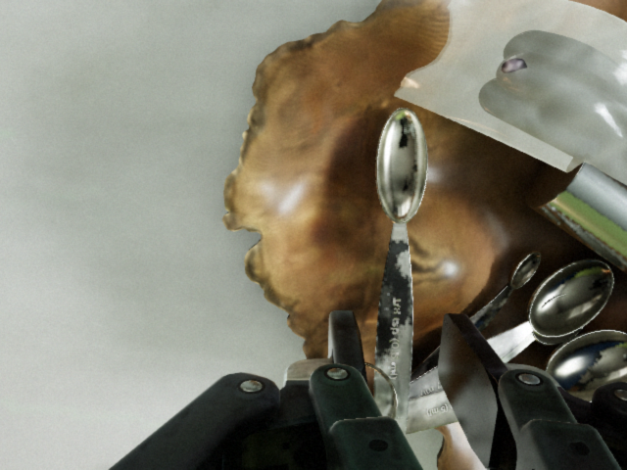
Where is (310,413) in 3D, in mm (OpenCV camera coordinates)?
(-1, 37, 114)

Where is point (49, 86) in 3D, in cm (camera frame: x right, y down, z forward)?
(-11.3, -6.3, 23.5)

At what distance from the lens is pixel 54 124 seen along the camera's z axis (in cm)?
23.9

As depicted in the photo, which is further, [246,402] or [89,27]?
[89,27]

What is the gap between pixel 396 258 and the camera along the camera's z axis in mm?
204

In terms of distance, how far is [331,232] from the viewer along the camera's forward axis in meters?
0.212

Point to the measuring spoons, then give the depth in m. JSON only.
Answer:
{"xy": [422, 398], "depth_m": 0.218}

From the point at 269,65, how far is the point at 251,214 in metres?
0.053

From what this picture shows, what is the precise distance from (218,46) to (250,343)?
135 mm

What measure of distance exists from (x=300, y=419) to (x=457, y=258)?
4.83 inches

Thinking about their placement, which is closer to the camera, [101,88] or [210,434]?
[210,434]

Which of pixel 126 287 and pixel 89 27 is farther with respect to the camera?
pixel 126 287

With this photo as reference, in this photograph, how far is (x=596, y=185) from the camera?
203 millimetres

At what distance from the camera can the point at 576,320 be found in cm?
23.5

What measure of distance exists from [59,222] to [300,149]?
0.122 metres

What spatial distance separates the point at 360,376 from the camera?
0.118 metres

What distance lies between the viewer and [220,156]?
0.242m

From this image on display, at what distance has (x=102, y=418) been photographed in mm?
273
